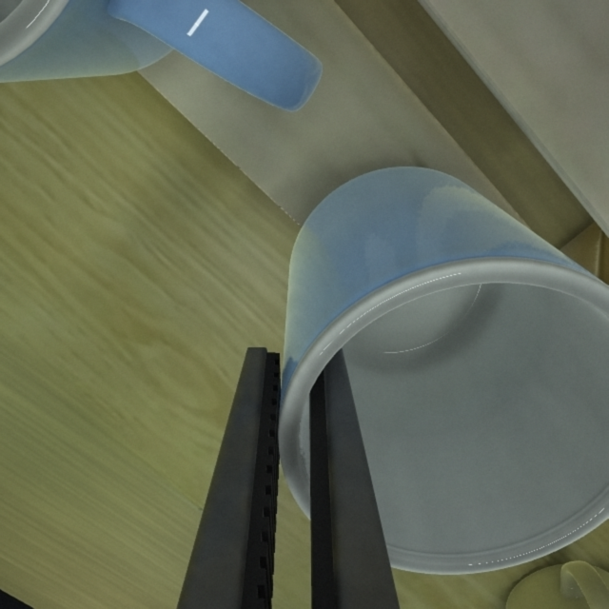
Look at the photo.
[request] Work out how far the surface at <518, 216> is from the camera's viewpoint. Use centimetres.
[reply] 19.4 centimetres
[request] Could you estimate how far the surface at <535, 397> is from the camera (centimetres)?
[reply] 14.5 centimetres
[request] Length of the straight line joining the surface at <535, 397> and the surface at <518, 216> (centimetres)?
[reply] 7.9 centimetres
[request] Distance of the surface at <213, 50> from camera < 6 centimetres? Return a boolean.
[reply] False
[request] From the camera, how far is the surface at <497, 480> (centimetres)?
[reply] 13.7 centimetres
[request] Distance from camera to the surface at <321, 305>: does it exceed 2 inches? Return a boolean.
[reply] True
